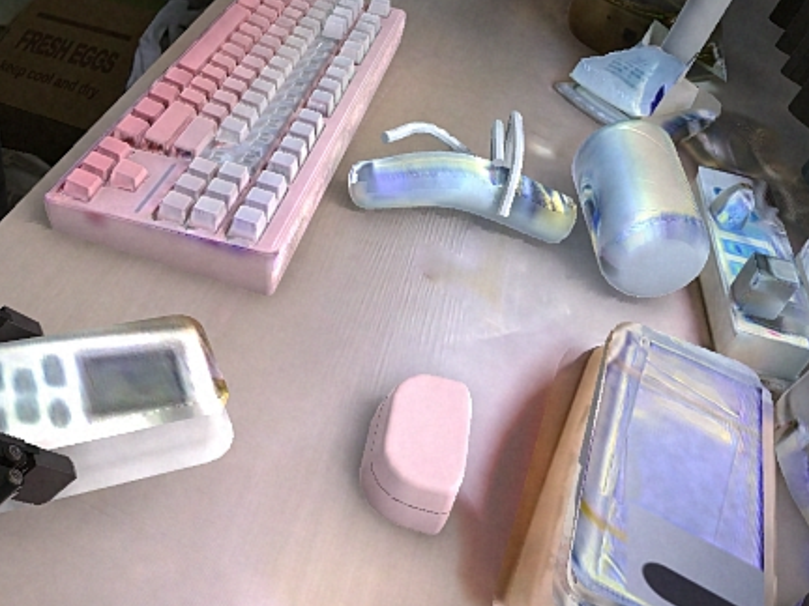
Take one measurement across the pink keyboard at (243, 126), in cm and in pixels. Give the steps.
True size ≈ 13.7 cm
Endpoints: (155, 81), (334, 172)
Size in the image = √((334 - 155)² + (172 - 81)²) = 201 px
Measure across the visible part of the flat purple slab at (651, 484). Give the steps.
True size ≈ 8.5 cm
Endpoints: (584, 472), (763, 506)
Size in the image = √((763 - 584)² + (506 - 472)²) = 182 px
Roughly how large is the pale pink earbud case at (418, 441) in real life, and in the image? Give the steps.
True size ≈ 7.6 cm
Endpoints: (399, 525), (434, 376)
Size in the image = √((434 - 399)² + (525 - 376)²) = 153 px
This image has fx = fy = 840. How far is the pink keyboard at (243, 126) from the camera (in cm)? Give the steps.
Depth = focal length · true size / size in the image = 840 · 13.7 / 201 = 57.3 cm
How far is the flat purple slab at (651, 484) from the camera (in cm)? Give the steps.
Depth = focal length · true size / size in the image = 840 · 8.5 / 182 = 39.2 cm
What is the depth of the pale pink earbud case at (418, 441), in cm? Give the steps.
Depth = focal length · true size / size in the image = 840 · 7.6 / 153 = 41.7 cm
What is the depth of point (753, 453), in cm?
40.7
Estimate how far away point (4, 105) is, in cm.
156.3
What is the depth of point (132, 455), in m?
0.31
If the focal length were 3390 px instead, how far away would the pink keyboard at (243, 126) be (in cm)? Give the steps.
Depth = focal length · true size / size in the image = 3390 · 13.7 / 201 = 231.1 cm
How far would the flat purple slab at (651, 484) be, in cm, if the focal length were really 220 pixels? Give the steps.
Depth = focal length · true size / size in the image = 220 · 8.5 / 182 = 10.3 cm
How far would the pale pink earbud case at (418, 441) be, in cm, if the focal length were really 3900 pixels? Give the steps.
Depth = focal length · true size / size in the image = 3900 · 7.6 / 153 = 193.7 cm
